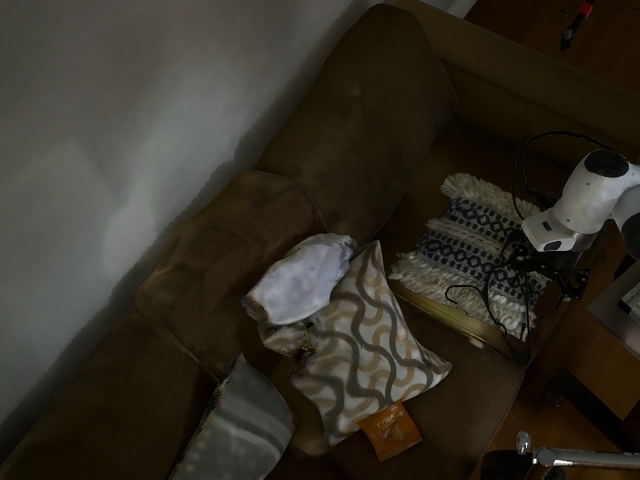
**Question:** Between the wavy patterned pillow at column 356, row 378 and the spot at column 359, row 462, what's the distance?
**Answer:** 0.8 ft

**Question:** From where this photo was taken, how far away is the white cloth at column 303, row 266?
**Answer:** 7.8 ft

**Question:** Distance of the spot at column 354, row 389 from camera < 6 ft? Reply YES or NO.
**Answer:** NO

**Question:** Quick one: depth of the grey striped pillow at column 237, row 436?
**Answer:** 7.5 ft

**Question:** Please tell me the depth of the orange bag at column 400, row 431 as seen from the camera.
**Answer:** 7.9 ft

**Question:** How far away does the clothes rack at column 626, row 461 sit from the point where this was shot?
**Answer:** 4.0 ft

